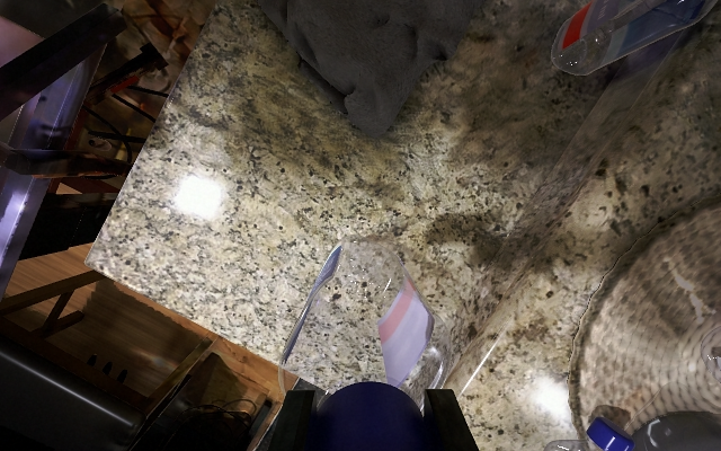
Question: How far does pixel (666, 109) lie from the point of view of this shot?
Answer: about 26.8cm

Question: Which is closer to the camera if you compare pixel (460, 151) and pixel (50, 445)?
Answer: pixel (460, 151)

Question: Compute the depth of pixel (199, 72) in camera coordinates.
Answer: about 36.0cm

